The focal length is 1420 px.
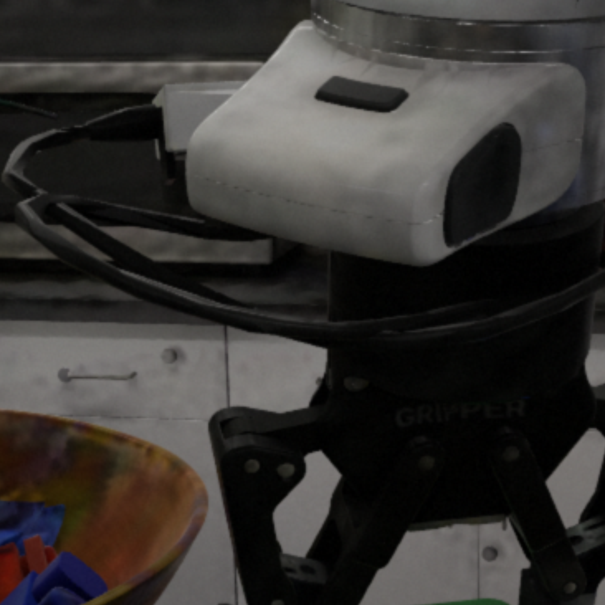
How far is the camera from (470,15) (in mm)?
326

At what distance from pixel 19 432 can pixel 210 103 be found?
1.342 feet

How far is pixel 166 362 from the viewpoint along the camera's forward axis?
2.240 m

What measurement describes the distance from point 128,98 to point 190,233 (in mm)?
2014

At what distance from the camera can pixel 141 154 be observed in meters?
2.364

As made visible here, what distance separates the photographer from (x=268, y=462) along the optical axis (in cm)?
39.2

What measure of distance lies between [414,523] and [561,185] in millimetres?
122

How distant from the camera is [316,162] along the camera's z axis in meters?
0.309

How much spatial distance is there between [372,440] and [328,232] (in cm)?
10.6

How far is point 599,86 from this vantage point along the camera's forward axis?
341 millimetres

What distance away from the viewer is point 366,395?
0.394 m

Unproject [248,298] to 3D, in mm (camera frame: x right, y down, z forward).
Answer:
(-83, -6, 2218)

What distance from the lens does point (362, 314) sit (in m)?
0.376

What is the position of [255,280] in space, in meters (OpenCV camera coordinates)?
(-0.077, -0.036, 2.364)

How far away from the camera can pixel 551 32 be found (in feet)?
1.081

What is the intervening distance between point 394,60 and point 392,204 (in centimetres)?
5.1

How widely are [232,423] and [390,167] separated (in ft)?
0.412

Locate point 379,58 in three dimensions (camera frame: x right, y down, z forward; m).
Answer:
(0.018, -0.057, 0.338)
